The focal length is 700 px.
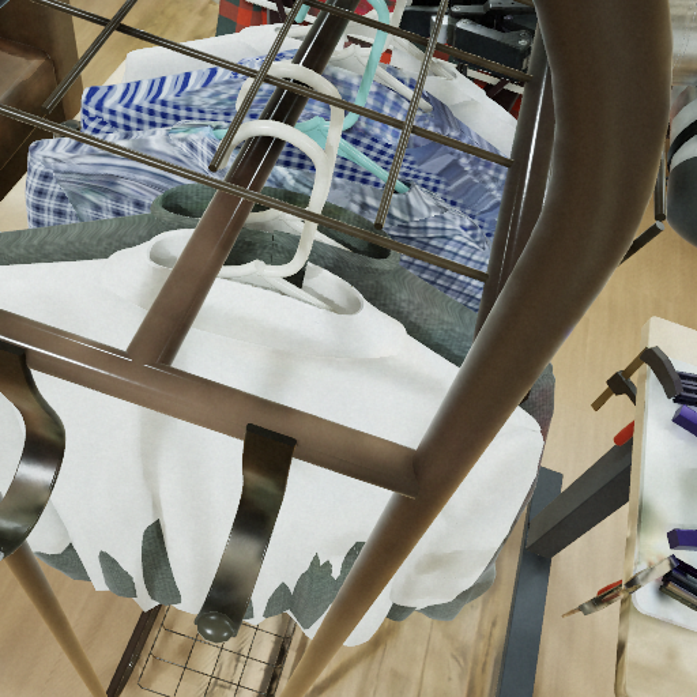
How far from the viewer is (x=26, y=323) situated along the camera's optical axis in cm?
24.0

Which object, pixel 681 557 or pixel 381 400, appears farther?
pixel 681 557

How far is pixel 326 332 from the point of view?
15.85 inches

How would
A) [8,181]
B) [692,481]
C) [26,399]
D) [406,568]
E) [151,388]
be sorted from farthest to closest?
[8,181] → [692,481] → [406,568] → [26,399] → [151,388]

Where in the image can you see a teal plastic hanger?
(365,82)

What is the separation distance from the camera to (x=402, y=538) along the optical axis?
0.27 meters

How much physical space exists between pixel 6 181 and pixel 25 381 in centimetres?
178.4

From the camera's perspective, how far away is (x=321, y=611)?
2.763ft

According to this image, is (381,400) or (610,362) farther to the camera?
(610,362)

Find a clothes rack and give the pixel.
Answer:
(587,146)

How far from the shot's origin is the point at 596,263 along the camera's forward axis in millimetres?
138

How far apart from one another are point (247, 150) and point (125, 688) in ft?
4.79

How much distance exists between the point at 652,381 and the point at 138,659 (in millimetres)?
1157

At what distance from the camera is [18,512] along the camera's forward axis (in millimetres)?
298

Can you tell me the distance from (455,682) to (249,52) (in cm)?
145.1

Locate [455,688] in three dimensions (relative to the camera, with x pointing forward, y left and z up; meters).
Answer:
(1.575, -0.241, -0.765)

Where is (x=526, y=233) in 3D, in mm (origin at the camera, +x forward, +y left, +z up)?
(217, -55, 36)

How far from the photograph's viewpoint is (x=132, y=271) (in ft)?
1.30

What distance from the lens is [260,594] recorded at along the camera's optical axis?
31.92 inches
